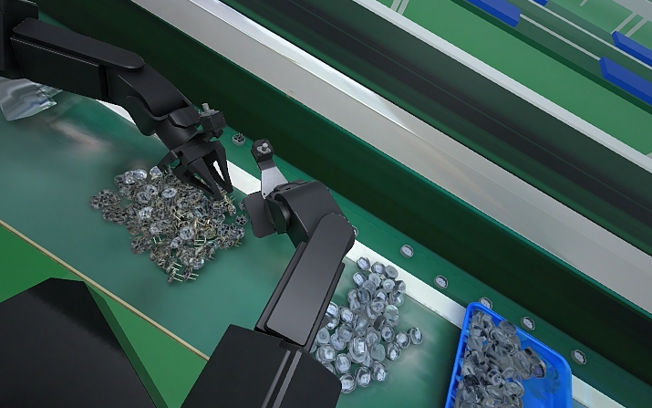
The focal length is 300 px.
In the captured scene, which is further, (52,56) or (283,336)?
(52,56)

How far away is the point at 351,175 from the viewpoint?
0.789 meters

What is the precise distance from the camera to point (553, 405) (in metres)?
0.607

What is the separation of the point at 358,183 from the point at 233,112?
375 mm

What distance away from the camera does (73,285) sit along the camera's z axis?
2.922 ft

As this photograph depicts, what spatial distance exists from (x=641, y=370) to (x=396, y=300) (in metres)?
0.654

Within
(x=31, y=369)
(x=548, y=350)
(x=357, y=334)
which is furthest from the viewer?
(x=31, y=369)

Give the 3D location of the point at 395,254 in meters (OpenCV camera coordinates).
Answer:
(0.160, 0.116, 0.701)

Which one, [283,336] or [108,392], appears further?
[108,392]

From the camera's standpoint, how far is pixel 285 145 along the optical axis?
2.547 ft

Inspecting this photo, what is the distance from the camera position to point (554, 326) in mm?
729

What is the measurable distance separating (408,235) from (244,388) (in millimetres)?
575

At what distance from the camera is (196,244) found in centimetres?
54.8

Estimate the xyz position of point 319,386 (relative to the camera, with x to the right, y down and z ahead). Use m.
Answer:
(-0.006, 0.154, 0.254)

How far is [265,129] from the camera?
2.578 ft

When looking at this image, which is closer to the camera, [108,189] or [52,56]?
[52,56]

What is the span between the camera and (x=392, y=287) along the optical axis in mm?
620

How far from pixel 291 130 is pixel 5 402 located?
981 mm

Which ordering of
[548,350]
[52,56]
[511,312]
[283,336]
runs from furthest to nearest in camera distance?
[511,312], [548,350], [52,56], [283,336]

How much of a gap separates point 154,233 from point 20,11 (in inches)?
14.03

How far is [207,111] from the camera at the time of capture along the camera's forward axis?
16.72 inches

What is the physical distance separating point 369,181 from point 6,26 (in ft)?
2.282

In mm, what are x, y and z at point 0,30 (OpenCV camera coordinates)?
(-420, -224, 378)
